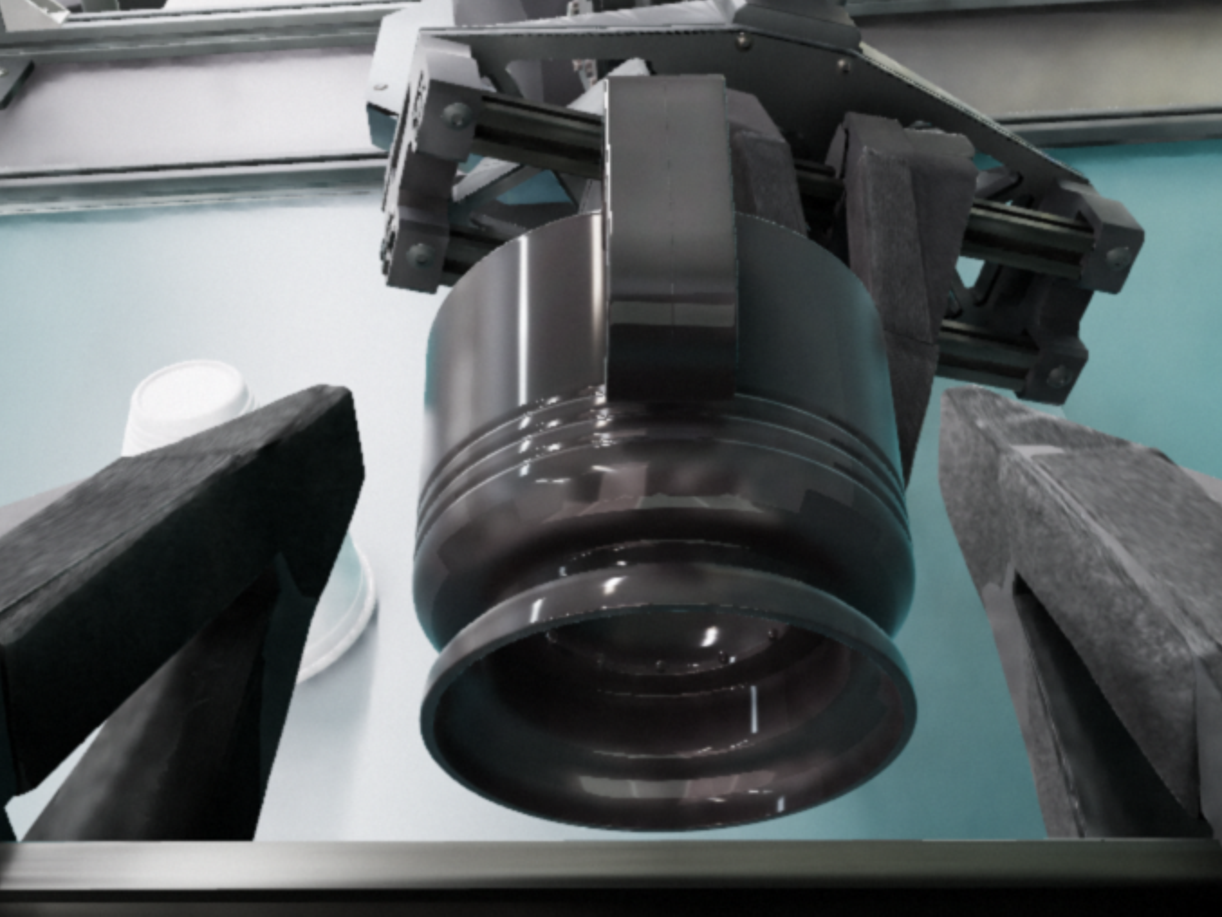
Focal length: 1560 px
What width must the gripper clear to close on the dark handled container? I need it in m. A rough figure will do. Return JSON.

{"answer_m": 0.07}

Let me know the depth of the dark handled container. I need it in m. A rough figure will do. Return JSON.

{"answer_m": 0.21}

